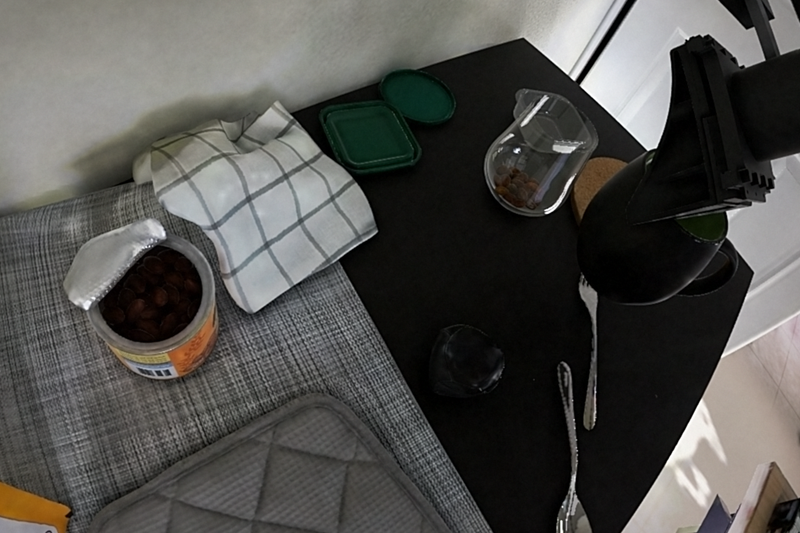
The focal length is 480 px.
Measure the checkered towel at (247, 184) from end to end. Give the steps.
Physical size ~ 14.9 cm
Opposite edges: (198, 126), (319, 270)
Apparent size = sqrt((319 - 198)**2 + (270 - 126)**2) = 188 px
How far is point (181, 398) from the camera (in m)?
0.297
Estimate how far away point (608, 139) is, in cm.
58.9
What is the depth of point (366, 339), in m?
0.355
